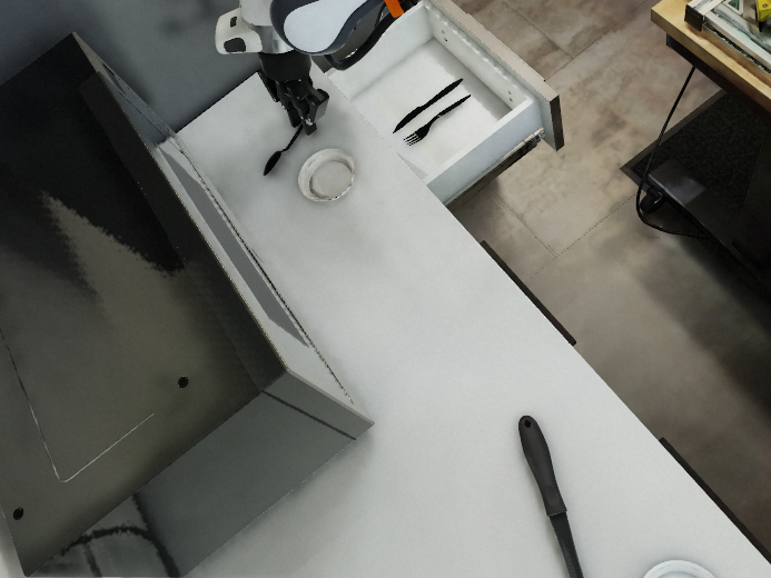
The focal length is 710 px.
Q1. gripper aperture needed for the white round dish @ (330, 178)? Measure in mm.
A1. 88

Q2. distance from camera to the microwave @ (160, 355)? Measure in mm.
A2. 712

